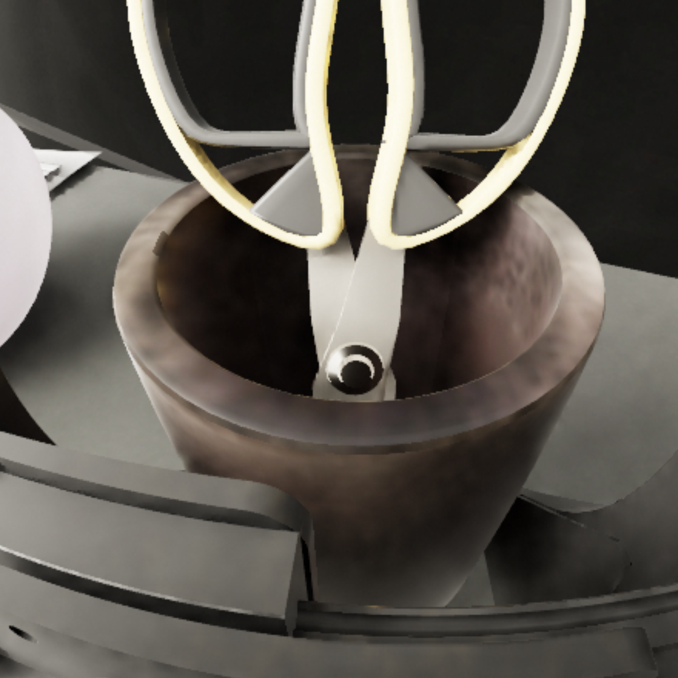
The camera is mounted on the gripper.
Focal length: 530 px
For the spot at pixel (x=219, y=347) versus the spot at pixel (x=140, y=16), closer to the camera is the spot at pixel (x=140, y=16).
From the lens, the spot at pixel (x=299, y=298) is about 0.131 metres away.
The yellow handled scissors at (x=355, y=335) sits 0.103 metres from the camera.
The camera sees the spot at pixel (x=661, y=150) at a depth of 0.530 metres.
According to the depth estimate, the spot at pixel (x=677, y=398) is 0.236 metres from the camera.
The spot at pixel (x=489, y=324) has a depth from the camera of 0.115 metres.
